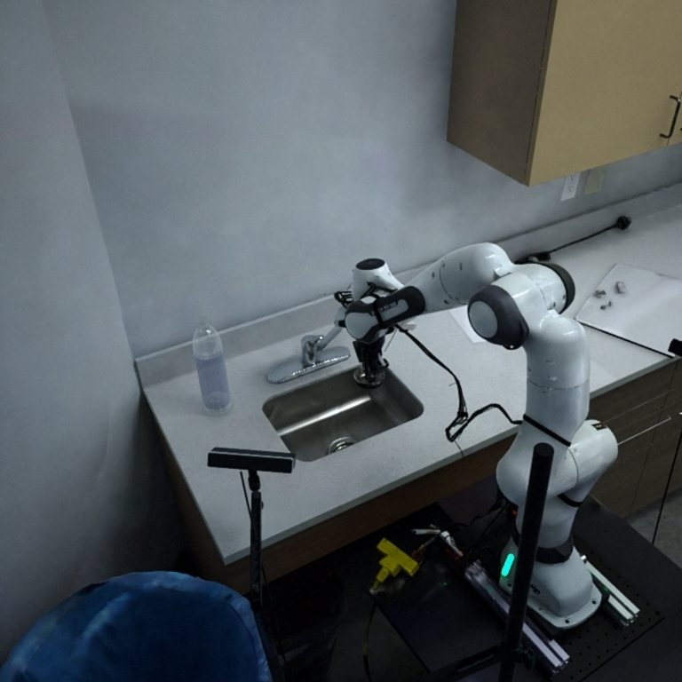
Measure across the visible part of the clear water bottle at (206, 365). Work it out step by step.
Real size ≈ 7.3 cm
Edges: (196, 368), (225, 362)
Apparent size = √((225 − 196)² + (368 − 362)²) = 30 px
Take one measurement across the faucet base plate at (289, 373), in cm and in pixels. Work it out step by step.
Real size ≈ 25.6 cm
Edges: (267, 378), (348, 349)
Apparent size = √((348 − 267)² + (378 − 349)²) = 86 px
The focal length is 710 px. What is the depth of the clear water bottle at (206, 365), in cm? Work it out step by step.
Depth = focal length × real size / apparent size = 710 × 7.3 / 30 = 172.8 cm
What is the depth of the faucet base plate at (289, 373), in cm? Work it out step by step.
Depth = focal length × real size / apparent size = 710 × 25.6 / 86 = 211.3 cm
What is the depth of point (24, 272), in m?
1.423
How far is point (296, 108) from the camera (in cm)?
172.9
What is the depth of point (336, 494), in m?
1.644
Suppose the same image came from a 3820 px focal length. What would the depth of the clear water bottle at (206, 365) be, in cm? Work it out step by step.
Depth = focal length × real size / apparent size = 3820 × 7.3 / 30 = 929.5 cm
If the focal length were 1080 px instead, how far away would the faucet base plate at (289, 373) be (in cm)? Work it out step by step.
Depth = focal length × real size / apparent size = 1080 × 25.6 / 86 = 321.5 cm
